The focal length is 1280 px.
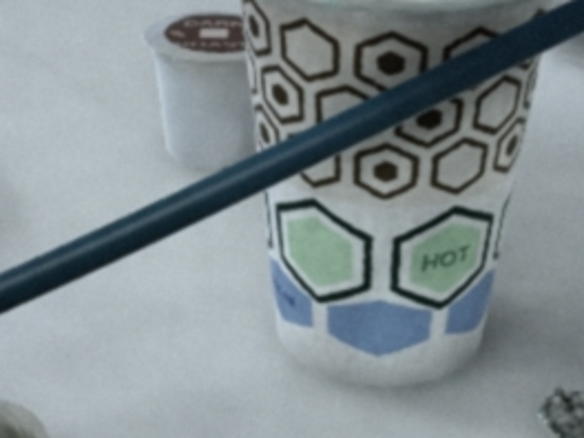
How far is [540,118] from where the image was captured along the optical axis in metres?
0.51

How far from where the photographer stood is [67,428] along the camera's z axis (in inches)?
13.26

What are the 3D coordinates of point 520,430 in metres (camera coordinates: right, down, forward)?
(0.060, 0.055, 0.336)

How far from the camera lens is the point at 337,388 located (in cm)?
35.2

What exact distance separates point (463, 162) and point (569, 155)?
17.8cm

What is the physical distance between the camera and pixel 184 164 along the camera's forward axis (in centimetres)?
46.9

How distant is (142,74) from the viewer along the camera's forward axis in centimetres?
54.4

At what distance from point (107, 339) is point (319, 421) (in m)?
0.07

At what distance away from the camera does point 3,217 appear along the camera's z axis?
1.421 ft

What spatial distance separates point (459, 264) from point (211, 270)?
0.323 feet

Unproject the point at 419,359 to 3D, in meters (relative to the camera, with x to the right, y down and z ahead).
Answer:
(0.034, 0.038, 0.348)

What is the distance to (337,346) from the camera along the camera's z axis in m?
0.35

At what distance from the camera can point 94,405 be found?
1.131ft

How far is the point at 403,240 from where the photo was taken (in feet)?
1.06

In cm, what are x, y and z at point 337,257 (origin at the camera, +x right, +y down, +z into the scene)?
(1.2, 1.0, 33.1)

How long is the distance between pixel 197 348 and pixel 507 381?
8.7 cm
